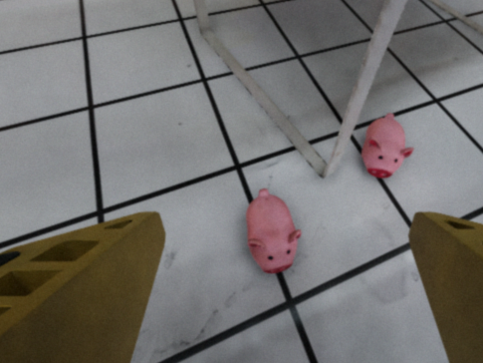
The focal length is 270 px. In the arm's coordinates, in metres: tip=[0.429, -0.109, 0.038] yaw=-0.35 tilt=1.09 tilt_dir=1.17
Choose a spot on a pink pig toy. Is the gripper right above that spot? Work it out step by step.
Pink pig toy: at (266, 245)
Going straight down, the gripper lands at: (274, 261)
Offset right in the picture ≈ -0.005 m
Offset up in the picture ≈ 0.008 m
Picture right, in the arm's axes = (cos(yaw), sin(yaw)) = (cos(-0.35), sin(-0.35)) = (0.939, -0.343)
Picture up, in the arm's axes = (-sin(yaw), cos(yaw)) = (0.343, 0.939)
Move = offset right · picture right + offset up · picture up = -0.005 · (0.939, -0.343) + 0.008 · (0.343, 0.939) = (-0.002, 0.009) m
New position = tip + move = (0.429, -0.109) + (-0.002, 0.009) = (0.427, -0.100) m
Distance to move = √((-0.002)² + 0.009²) = 0.009 m
Lined up (within 0.02 m)? 0.009 < 0.02, so yes
